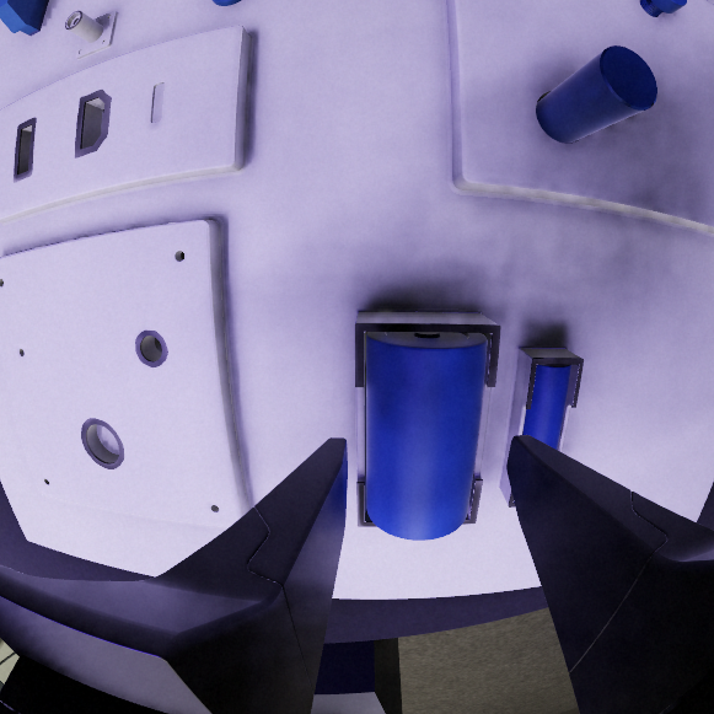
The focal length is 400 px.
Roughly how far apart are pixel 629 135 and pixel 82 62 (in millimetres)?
197

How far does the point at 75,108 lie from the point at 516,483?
0.594 ft

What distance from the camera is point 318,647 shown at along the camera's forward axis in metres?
0.058

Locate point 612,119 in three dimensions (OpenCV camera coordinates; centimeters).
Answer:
(5.9, -5.6, 6.7)

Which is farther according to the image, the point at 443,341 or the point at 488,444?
the point at 488,444

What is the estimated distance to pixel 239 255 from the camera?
0.118 metres

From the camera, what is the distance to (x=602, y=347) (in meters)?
0.121

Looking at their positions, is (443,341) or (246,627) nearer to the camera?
(246,627)

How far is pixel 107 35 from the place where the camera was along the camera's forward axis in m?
0.093

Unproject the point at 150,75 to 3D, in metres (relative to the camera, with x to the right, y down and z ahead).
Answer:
(-0.068, -0.091, 0.094)

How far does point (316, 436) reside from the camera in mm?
133

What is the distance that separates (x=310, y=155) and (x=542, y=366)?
0.095 metres

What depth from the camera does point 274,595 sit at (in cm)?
3.9

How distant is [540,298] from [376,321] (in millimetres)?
56

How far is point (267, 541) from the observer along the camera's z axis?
0.162ft

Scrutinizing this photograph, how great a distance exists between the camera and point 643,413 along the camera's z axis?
0.418ft

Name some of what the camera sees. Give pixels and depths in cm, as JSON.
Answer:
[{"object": "large blue cylinder", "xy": [401, 393], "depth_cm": 9.5}, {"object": "thin blue rod", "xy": [547, 391], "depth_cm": 11.1}]
